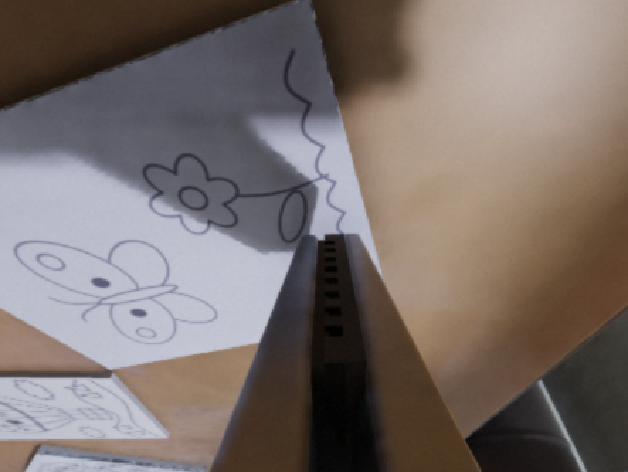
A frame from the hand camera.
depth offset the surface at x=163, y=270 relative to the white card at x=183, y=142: 26 millimeters
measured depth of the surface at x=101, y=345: 123 millimeters
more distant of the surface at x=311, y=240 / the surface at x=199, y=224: The surface at x=199, y=224
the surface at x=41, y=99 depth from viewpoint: 65 millimeters
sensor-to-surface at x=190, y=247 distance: 88 millimeters
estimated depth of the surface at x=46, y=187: 77 millimeters
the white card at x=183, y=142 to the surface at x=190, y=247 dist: 30 millimeters
